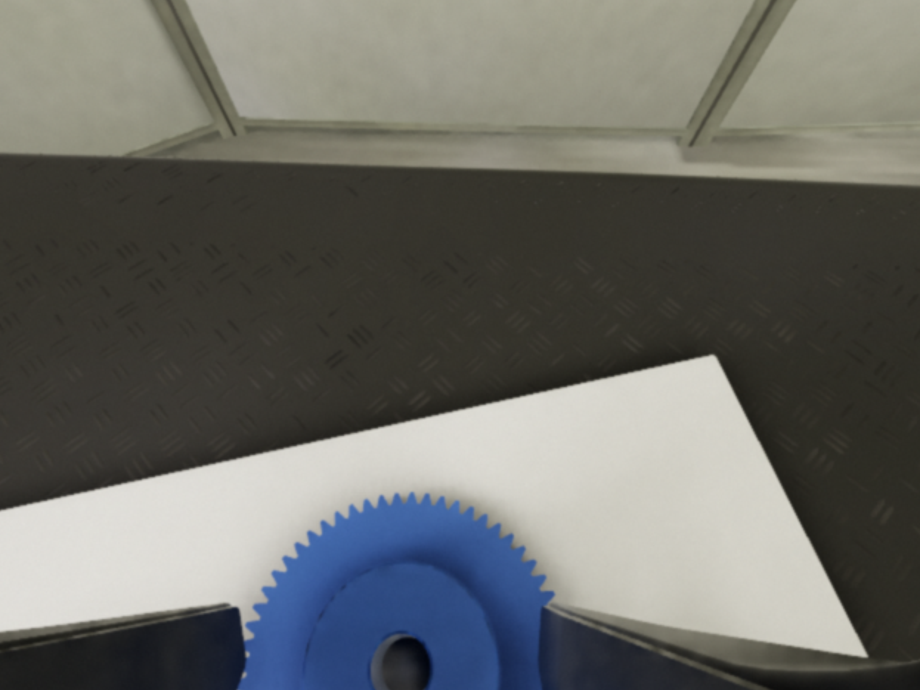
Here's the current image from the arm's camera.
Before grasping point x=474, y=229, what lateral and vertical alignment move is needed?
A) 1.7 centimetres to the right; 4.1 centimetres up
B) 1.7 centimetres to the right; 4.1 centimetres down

A

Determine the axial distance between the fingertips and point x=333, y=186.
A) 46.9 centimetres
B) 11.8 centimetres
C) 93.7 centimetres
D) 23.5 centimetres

B

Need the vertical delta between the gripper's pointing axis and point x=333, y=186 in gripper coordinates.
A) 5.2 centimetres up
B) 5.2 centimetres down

A

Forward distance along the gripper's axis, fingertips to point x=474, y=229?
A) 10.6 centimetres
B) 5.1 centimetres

A

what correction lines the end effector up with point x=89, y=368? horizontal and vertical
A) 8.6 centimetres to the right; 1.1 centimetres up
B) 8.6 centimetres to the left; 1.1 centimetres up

B

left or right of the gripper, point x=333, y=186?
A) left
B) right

A

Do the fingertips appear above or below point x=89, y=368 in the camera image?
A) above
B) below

B

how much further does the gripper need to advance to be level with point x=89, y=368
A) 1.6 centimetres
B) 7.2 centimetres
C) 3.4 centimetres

B

